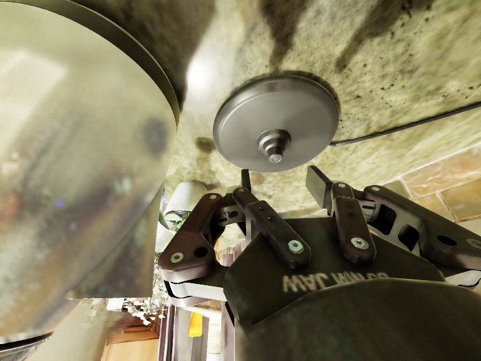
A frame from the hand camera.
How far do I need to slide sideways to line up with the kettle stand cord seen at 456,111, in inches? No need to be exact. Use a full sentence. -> The lateral offset of the kettle stand cord seen at 456,111 from the gripper fingertips is 9 in right.
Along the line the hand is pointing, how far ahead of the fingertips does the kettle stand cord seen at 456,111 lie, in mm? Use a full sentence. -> The gripper's remaining advance to be level with the kettle stand cord seen at 456,111 is 67 mm.
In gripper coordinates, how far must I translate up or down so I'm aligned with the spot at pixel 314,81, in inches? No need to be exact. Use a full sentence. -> For the arm to point straight at the spot at pixel 314,81, its up/down shift in gripper coordinates is 3 in up.
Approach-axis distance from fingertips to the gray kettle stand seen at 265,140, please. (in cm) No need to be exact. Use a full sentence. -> Looking down the gripper's axis, the fingertips are behind the gray kettle stand seen at 265,140 by 7 cm.
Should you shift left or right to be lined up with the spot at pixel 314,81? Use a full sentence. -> Aligning the TCP with the spot at pixel 314,81 requires a shift to the right.
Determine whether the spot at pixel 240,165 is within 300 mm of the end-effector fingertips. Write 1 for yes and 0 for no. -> 1
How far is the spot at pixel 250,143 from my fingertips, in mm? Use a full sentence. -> The gap from the gripper tips to the spot at pixel 250,143 is around 85 mm.
